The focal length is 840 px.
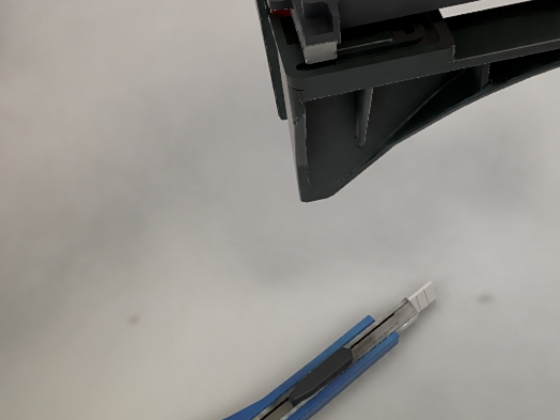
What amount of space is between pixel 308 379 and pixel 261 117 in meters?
0.180

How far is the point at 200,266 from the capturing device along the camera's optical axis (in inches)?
16.99

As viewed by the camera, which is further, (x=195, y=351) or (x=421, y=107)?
(x=195, y=351)

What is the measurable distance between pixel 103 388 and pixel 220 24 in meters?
0.265

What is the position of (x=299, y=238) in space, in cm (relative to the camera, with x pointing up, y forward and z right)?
(-1.5, 44.0, 1.0)

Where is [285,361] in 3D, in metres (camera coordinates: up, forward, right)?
(-0.071, 0.396, 0.003)

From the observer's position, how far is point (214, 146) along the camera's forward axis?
0.483 m

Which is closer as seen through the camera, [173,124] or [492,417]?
[492,417]

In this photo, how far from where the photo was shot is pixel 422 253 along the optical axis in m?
0.431

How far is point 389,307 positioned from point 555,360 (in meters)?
0.081

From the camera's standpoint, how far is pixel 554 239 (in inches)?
17.07

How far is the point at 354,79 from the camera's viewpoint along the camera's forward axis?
242 mm

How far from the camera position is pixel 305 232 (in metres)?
0.443

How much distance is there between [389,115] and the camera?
0.284 metres

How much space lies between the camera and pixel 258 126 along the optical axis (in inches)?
19.39

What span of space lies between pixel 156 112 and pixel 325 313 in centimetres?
17.2

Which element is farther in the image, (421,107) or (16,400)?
(16,400)
